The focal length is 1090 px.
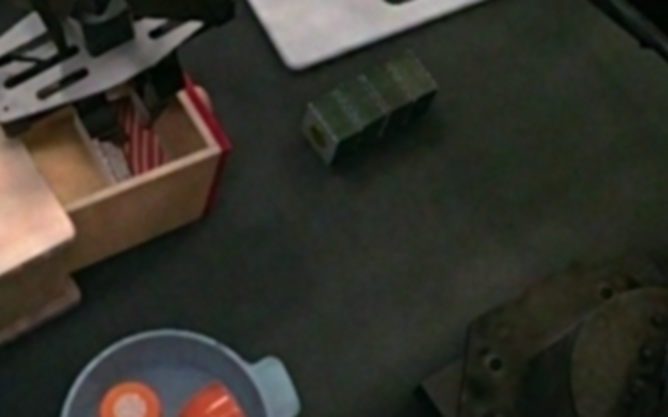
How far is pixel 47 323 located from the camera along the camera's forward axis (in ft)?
2.261

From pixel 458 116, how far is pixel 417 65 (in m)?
0.057

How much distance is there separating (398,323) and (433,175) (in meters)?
0.116

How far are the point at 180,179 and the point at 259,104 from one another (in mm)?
139

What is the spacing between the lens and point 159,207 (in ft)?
2.243

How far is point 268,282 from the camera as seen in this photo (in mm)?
727

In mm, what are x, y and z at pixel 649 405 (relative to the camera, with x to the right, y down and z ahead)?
(167, 104, 597)

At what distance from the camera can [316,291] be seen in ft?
2.395

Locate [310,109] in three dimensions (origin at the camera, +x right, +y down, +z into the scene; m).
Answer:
(-0.016, -0.068, 0.749)

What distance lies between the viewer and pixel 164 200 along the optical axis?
0.679 metres

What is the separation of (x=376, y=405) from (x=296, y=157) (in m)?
0.182

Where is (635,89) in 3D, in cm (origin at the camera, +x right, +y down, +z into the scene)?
(23.0, -9.1, 84.5)

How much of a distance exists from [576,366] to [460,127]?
245 millimetres

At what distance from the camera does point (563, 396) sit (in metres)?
0.614

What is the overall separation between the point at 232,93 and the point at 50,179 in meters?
0.148

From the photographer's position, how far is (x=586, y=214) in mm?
790

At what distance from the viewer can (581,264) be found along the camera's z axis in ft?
2.375

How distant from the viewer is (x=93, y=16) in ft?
1.774
